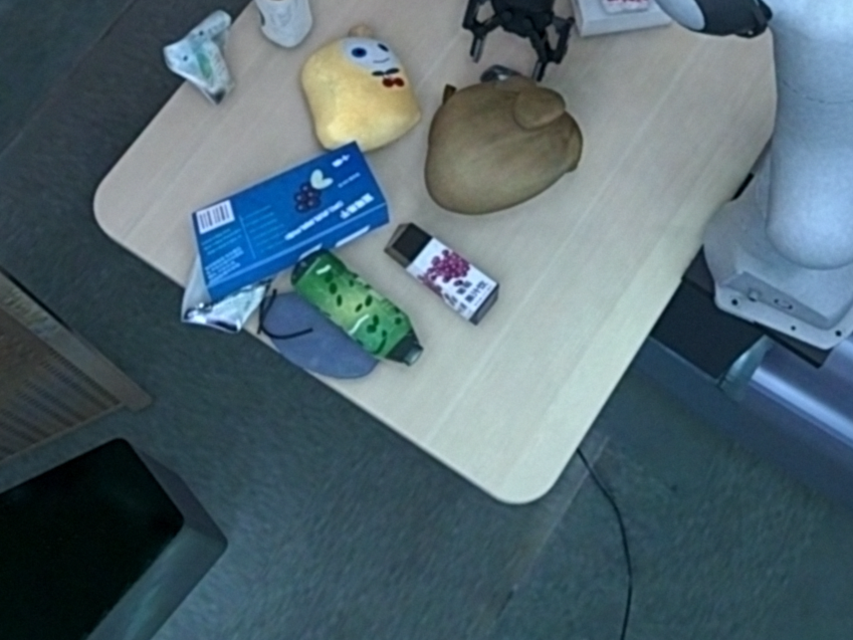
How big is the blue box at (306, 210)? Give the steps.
Actual size ≈ 23.0 cm
Endpoints: (200, 258), (375, 180)
Apparent size = √((375 − 200)² + (258 − 180)²) = 192 px
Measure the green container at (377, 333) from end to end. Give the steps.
Actual size ≈ 17.3 cm
Endpoints: (300, 259), (408, 351)
Apparent size = √((408 − 300)² + (351 − 259)²) = 142 px
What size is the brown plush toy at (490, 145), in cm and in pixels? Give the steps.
Actual size ≈ 19.0 cm
Endpoints: (427, 153), (582, 134)
Apparent size = √((582 − 427)² + (153 − 134)²) = 156 px
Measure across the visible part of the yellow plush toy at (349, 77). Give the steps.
Actual size ≈ 15.9 cm
Endpoints: (333, 40), (380, 146)
Apparent size = √((380 − 333)² + (146 − 40)²) = 116 px
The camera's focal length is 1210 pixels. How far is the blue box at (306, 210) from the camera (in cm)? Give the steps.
Depth = focal length × actual size ÷ apparent size = 1210 × 23.0 ÷ 192 = 144.9 cm
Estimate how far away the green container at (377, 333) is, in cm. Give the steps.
Depth = focal length × actual size ÷ apparent size = 1210 × 17.3 ÷ 142 = 147.4 cm
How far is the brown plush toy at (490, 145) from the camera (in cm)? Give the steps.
Depth = focal length × actual size ÷ apparent size = 1210 × 19.0 ÷ 156 = 147.4 cm
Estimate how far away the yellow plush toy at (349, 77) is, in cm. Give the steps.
Depth = focal length × actual size ÷ apparent size = 1210 × 15.9 ÷ 116 = 165.9 cm
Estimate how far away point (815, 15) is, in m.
0.989
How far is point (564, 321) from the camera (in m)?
1.531
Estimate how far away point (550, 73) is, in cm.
165.5
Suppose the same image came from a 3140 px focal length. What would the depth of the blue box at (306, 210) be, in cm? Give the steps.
Depth = focal length × actual size ÷ apparent size = 3140 × 23.0 ÷ 192 = 376.1 cm
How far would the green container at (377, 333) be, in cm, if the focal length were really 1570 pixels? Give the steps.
Depth = focal length × actual size ÷ apparent size = 1570 × 17.3 ÷ 142 = 191.3 cm
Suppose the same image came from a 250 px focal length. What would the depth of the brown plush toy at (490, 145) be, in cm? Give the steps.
Depth = focal length × actual size ÷ apparent size = 250 × 19.0 ÷ 156 = 30.4 cm
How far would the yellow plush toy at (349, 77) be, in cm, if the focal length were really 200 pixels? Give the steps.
Depth = focal length × actual size ÷ apparent size = 200 × 15.9 ÷ 116 = 27.4 cm
